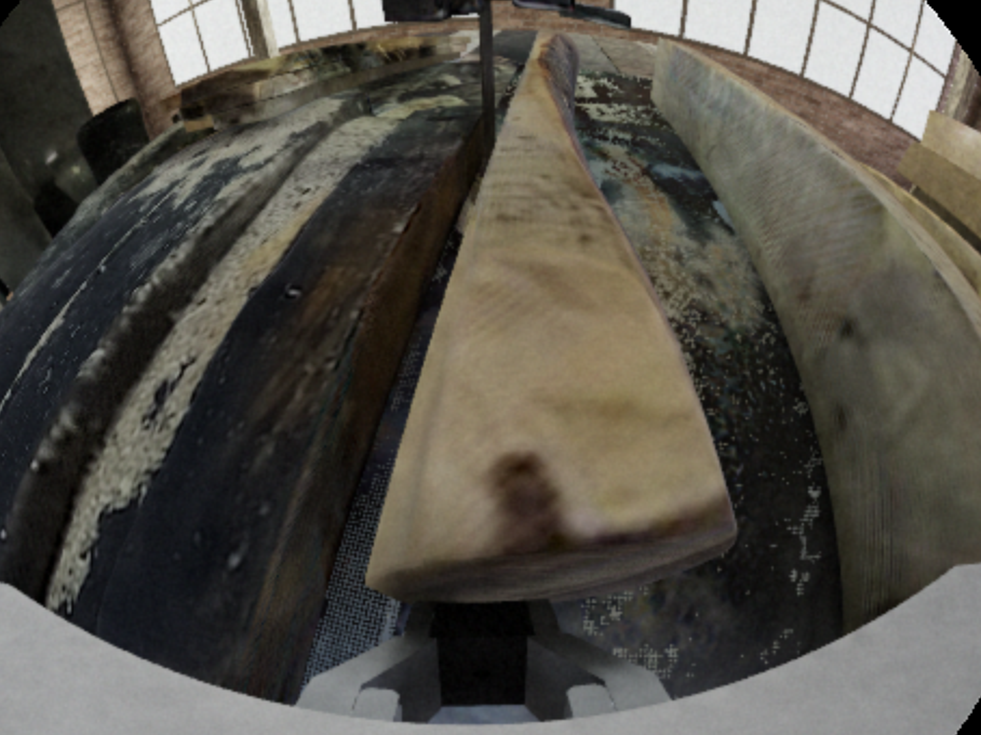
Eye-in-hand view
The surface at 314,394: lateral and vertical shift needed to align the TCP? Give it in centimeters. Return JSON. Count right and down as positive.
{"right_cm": -6.5, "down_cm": -5.2}

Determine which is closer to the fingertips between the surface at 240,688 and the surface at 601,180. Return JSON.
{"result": "surface at 240,688"}

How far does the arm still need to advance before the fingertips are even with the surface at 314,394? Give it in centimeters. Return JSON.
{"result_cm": 6.7}

